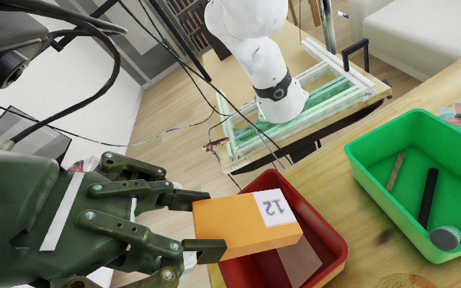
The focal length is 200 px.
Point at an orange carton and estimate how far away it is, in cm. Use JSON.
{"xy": [271, 212], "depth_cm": 19.9}
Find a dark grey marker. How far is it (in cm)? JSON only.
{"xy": [443, 237], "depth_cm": 15.7}
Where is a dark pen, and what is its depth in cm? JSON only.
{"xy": [431, 176], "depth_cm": 25.6}
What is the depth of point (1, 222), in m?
0.094
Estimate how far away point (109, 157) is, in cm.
18.3
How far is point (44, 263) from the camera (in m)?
0.101
